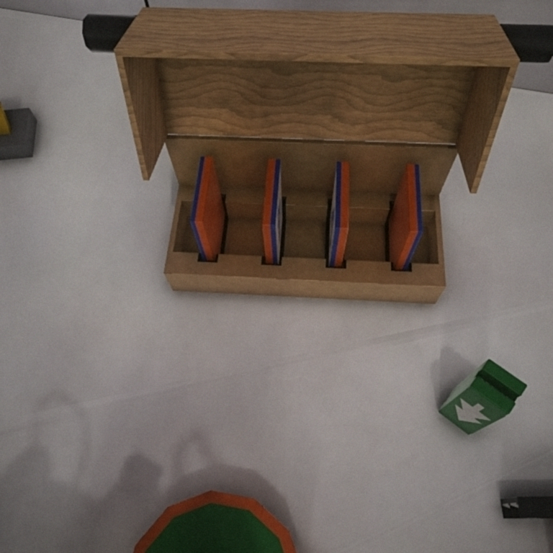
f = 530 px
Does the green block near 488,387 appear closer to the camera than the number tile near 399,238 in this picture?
Yes.
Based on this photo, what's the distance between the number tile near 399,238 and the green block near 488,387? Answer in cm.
11.0
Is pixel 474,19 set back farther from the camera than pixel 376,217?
No.
